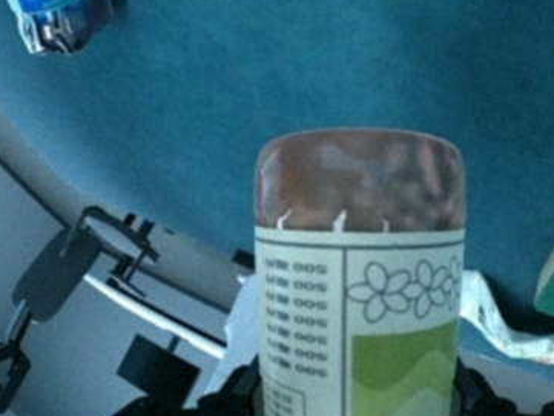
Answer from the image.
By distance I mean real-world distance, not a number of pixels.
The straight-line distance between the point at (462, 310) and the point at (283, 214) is 12.2 inches.
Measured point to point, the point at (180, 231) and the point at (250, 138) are 13.4 inches apart.
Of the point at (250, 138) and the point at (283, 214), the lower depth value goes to the point at (283, 214).
